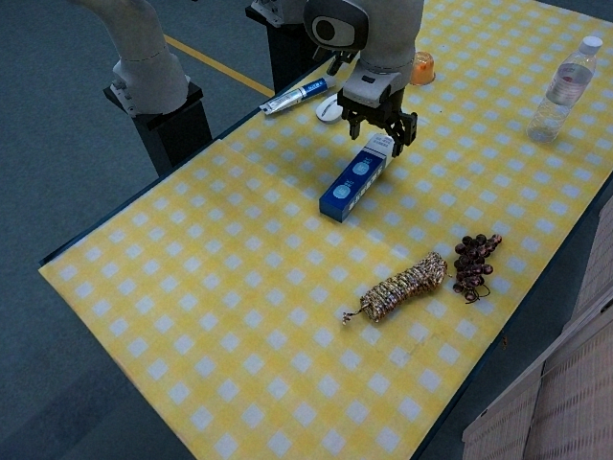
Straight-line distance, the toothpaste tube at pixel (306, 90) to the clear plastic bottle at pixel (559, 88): 527 millimetres.
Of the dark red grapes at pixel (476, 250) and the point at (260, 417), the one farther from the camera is the dark red grapes at pixel (476, 250).
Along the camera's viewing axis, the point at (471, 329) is 730 millimetres out.
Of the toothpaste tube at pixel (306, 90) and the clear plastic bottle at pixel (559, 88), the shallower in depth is the clear plastic bottle.
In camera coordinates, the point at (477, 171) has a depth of 930 millimetres.
